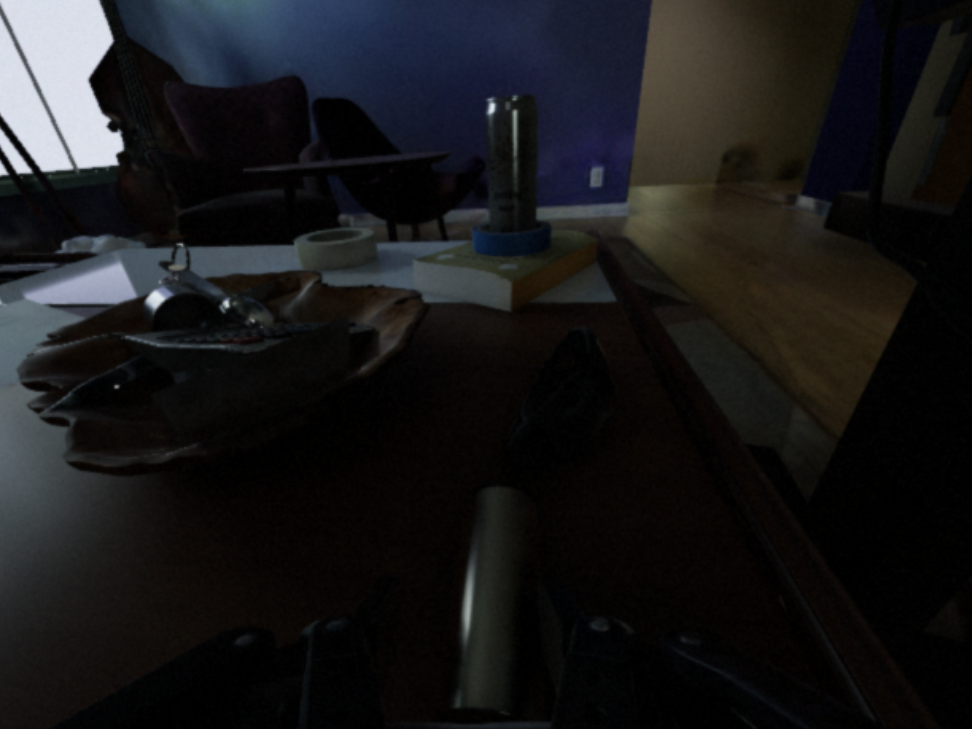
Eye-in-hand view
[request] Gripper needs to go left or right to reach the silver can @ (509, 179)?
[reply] right
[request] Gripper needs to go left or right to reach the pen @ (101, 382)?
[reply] left
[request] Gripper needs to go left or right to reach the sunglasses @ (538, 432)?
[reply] right
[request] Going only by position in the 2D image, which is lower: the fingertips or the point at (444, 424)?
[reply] the fingertips
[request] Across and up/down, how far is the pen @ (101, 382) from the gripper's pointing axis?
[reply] 8.8 inches left; 3.4 inches up
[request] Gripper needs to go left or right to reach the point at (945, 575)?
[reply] right
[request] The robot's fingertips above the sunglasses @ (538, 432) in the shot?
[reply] no
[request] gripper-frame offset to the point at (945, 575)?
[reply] 12.9 inches right; 1.7 inches down; 6.0 inches forward
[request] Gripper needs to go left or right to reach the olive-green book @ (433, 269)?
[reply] left
